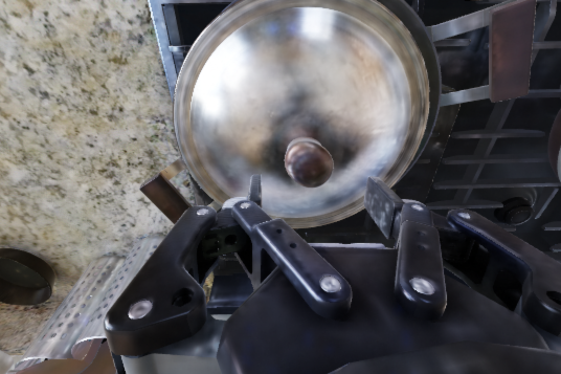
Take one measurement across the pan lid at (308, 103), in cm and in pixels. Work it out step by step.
Physical size ≈ 25.9 cm
Edge pixels: (182, 64), (421, 139)
Size in pixels = √((421 − 182)² + (139 − 64)²) = 250 px
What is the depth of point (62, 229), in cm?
47.2
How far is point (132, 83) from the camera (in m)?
0.337
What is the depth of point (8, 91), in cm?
34.0
